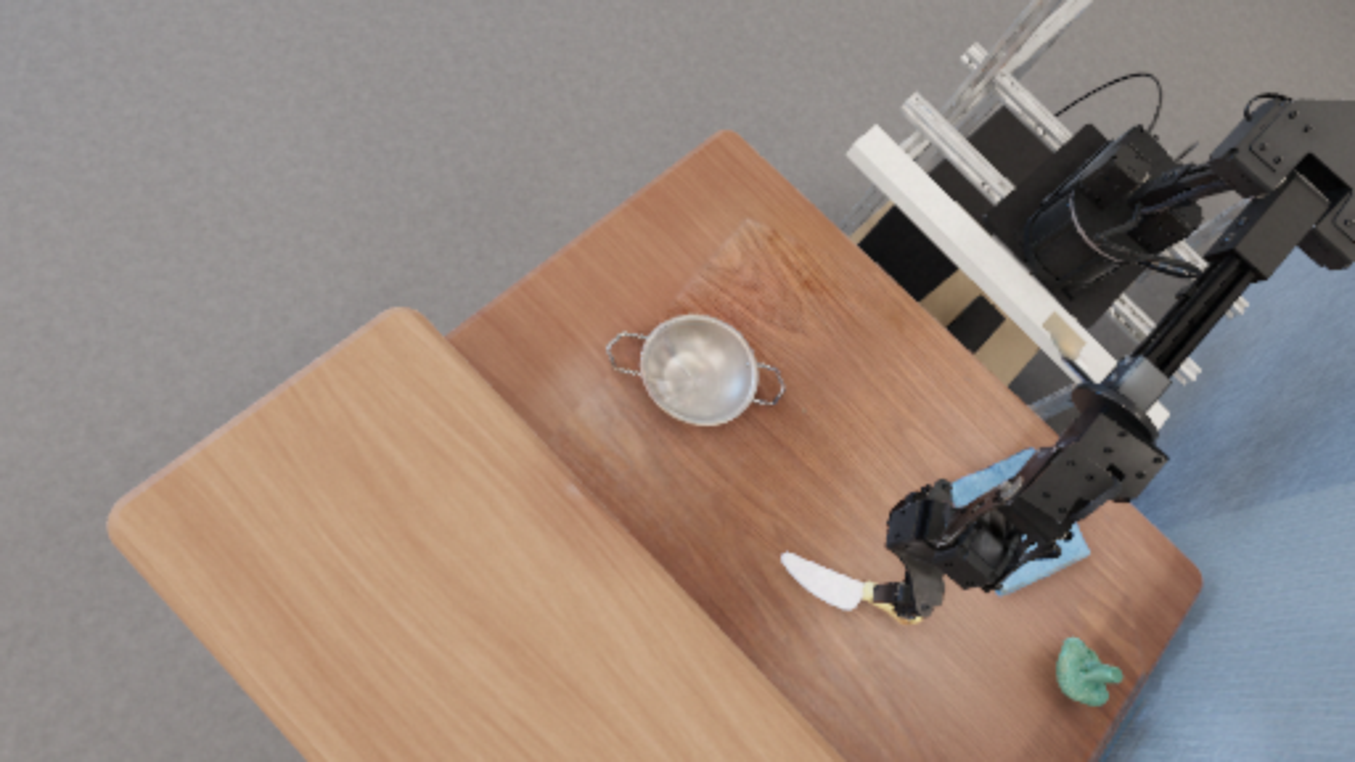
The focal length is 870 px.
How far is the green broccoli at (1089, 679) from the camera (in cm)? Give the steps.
Physical span ≈ 5.2 cm
Edge pixels: (1058, 656), (1108, 693)
Span in pixels = √((1108 − 1058)² + (693 − 656)²) = 62 px
Distance from the camera = focal length × physical span / span in pixels = 870 × 5.2 / 62 = 73.0 cm
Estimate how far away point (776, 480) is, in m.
0.726
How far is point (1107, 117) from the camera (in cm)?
188.1
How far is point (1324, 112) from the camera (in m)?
0.507
